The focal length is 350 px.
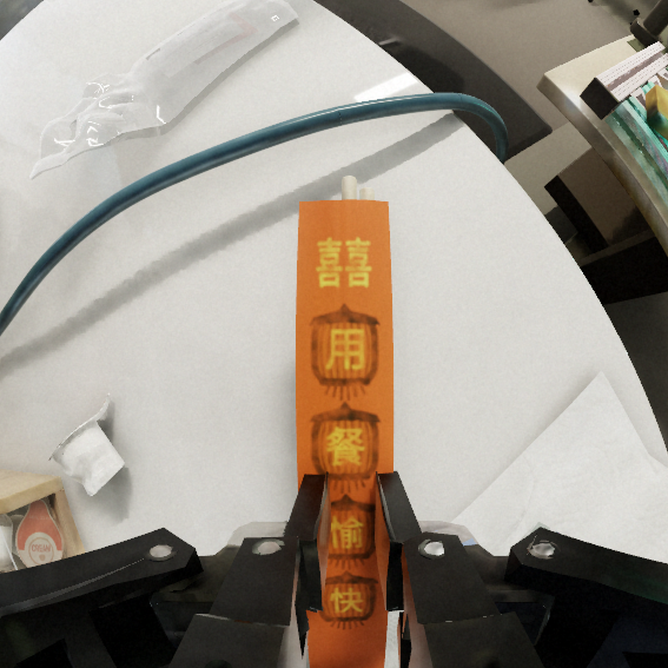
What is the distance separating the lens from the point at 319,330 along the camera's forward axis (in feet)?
0.32

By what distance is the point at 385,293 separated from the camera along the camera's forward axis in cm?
9.7

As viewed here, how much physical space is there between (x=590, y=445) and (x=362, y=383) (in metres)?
0.12

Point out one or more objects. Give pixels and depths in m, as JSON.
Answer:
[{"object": "creamer cup", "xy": [84, 464], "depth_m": 0.117}, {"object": "clear packet", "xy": [174, 75], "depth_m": 0.143}, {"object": "cable", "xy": [219, 151], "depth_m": 0.118}]

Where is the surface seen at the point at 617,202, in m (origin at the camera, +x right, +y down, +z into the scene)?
(0.877, -0.402, 0.762)

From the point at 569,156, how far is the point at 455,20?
0.85 metres

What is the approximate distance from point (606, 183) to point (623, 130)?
78.6cm

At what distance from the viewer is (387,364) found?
0.10 metres

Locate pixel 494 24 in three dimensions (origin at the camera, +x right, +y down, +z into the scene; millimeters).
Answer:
(754, -1484, 1057)

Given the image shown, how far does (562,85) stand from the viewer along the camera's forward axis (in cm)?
25.8

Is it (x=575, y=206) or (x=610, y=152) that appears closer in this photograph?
(x=610, y=152)

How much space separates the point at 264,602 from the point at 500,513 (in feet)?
0.44

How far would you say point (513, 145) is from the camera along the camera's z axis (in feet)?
3.29

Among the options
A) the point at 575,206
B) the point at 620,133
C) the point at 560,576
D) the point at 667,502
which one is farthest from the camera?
the point at 575,206

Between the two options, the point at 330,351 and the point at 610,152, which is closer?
the point at 330,351

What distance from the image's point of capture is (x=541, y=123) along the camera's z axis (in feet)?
3.29

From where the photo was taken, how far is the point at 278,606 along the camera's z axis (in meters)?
0.04

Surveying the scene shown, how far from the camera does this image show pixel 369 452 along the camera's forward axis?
9.3 centimetres
